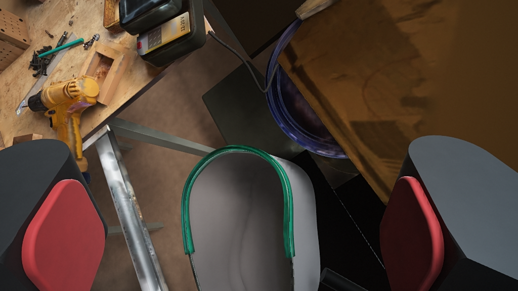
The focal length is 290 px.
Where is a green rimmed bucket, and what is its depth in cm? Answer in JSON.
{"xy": [263, 220], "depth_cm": 74.5}
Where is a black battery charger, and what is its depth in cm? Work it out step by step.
Location: (169, 45)
Opposite edges: (144, 60), (203, 14)
Apparent size = √((203 − 144)² + (60 − 14)²) = 75 px
Real size ≈ 12.7 cm
Distance from the camera = focal length × real size / apparent size = 290 × 12.7 / 75 = 49.1 cm
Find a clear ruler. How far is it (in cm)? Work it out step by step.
Location: (31, 93)
Opposite edges: (16, 114), (63, 49)
Apparent size = √((63 − 16)² + (114 − 49)²) = 80 px
Real size ≈ 18.8 cm
Distance from the camera = focal length × real size / apparent size = 290 × 18.8 / 80 = 68.2 cm
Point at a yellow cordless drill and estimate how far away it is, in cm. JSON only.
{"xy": [67, 102], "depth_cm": 53.4}
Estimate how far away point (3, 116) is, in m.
0.692
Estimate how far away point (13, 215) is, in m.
0.071
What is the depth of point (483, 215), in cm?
7.0
